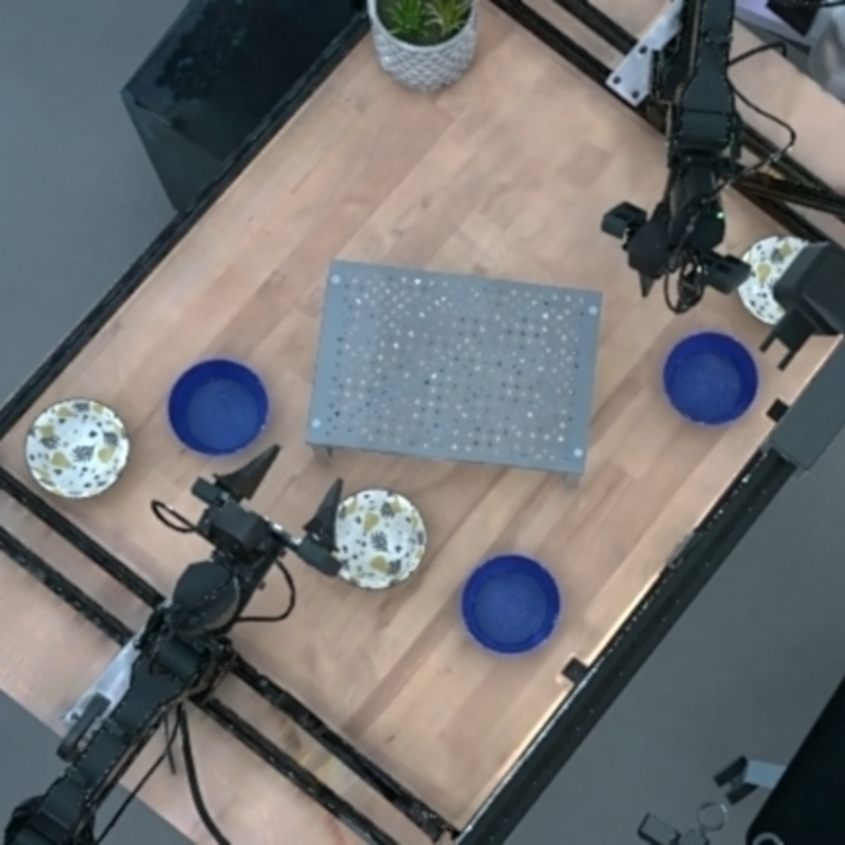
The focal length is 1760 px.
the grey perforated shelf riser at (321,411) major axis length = 1 ft.
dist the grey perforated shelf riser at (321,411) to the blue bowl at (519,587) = 1 ft.
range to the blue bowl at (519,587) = 7 ft.
